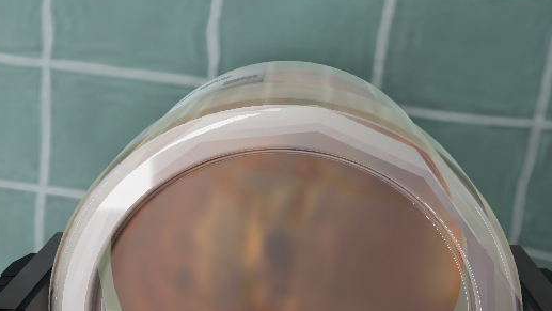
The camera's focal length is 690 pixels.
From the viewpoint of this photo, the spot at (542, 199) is 8 in away.
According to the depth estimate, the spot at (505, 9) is 8 in from the camera.
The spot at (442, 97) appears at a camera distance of 8 in.
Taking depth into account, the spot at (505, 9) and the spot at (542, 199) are 2 in apart.
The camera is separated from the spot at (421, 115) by 8 in.
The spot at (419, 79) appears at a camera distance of 8 in.
